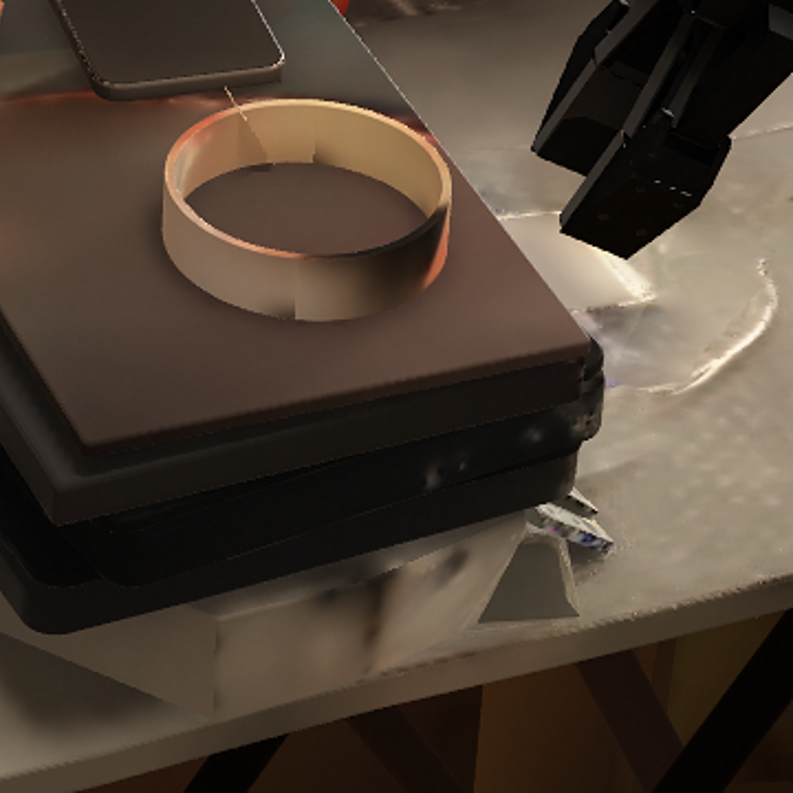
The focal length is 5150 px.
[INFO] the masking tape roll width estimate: 0.1 m
